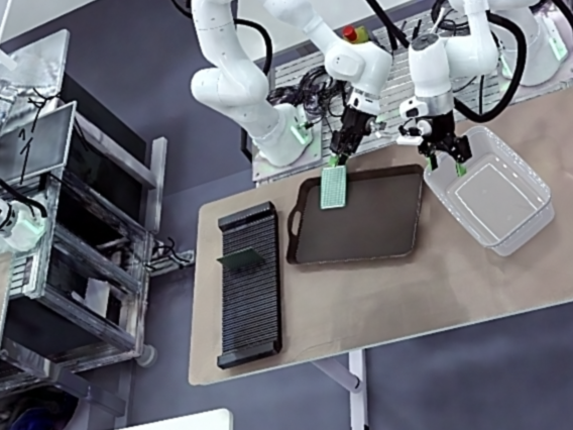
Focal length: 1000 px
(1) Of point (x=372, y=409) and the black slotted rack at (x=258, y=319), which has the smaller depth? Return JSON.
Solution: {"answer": "black slotted rack at (x=258, y=319)"}
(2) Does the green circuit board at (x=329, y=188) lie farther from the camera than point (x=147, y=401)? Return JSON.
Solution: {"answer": false}
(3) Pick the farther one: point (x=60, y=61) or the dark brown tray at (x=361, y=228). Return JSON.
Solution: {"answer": "point (x=60, y=61)"}
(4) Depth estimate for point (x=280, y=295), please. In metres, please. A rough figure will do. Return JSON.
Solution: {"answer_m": 2.8}
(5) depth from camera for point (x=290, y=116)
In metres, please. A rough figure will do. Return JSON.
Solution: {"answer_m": 3.1}
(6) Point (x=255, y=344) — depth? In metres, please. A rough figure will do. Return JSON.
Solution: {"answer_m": 2.7}
